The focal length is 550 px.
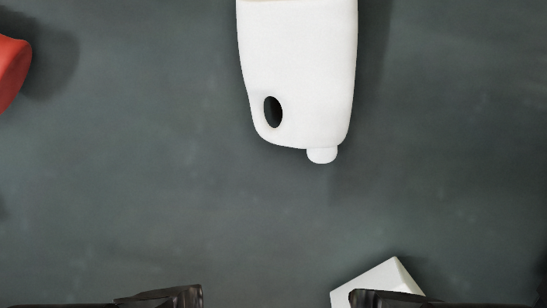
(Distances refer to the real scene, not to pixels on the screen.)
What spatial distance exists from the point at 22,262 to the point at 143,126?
9.2 cm

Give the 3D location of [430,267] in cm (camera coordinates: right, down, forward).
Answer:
(7.4, 5.3, 25.6)

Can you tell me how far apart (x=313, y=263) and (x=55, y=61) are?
0.14 m

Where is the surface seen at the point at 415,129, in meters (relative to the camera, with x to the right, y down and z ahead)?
(0.059, -0.010, 0.226)

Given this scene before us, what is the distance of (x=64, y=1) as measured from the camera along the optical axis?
20.3cm

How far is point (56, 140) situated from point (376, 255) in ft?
0.49

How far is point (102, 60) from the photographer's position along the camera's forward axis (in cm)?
21.3

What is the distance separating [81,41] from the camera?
0.688 feet

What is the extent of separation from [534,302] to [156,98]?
20.2 cm

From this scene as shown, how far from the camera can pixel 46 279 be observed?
0.846 ft

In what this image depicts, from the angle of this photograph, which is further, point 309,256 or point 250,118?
point 309,256

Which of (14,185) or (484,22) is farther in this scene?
(14,185)

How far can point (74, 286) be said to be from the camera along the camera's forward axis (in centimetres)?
26.0

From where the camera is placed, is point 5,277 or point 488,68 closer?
point 488,68

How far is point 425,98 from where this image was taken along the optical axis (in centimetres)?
22.0

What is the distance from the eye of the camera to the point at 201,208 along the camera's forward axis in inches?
9.52

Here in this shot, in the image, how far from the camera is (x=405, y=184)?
0.778ft

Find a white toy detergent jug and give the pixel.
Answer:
(286, 24)
